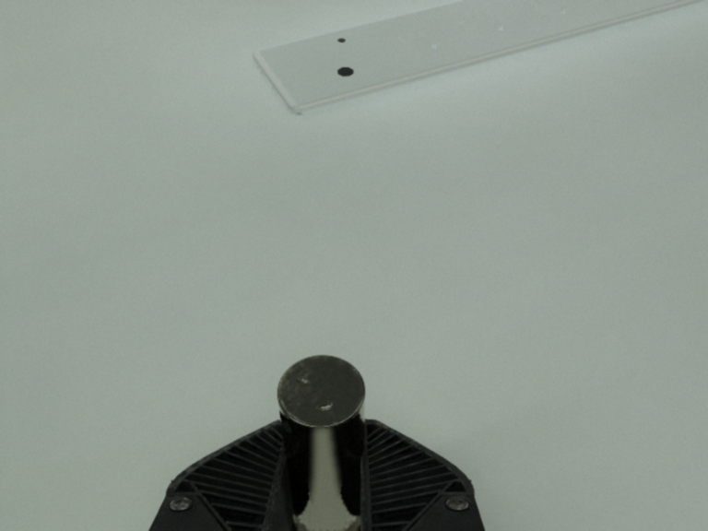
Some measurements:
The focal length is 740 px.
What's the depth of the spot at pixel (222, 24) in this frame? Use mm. Its depth is about 417 mm.
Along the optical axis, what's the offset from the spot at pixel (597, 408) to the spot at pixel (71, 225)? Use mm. It's 59 mm deeper.
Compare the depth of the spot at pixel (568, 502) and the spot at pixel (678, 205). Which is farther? The spot at pixel (678, 205) is farther.
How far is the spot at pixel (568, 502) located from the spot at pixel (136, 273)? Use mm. Around 175 mm, point to point.
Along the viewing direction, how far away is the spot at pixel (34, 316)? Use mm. About 273 mm.
